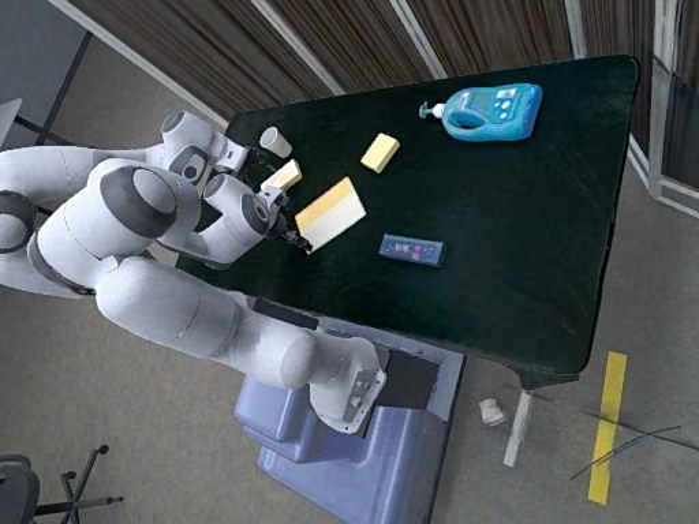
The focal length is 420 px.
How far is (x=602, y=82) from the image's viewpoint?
0.927 m

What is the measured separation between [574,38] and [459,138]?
32.09 inches

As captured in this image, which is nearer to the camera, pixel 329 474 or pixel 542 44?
pixel 329 474

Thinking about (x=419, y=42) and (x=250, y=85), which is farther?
(x=250, y=85)

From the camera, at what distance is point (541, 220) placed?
0.906 meters

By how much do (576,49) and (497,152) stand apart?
84.2cm

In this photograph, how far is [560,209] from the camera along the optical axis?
35.11 inches

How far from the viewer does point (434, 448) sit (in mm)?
1360

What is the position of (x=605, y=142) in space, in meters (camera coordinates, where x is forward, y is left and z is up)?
(0.884, -0.539, 0.252)

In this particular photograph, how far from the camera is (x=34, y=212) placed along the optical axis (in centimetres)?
81.8

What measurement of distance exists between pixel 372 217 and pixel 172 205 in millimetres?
665

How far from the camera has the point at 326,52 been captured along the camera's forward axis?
1852 mm

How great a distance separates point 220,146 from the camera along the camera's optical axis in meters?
1.076

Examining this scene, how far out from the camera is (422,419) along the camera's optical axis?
1.282m

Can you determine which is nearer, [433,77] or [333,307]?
[333,307]

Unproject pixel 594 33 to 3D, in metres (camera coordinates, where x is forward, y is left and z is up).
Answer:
(1.314, -0.768, 0.716)

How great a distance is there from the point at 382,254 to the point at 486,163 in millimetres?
337
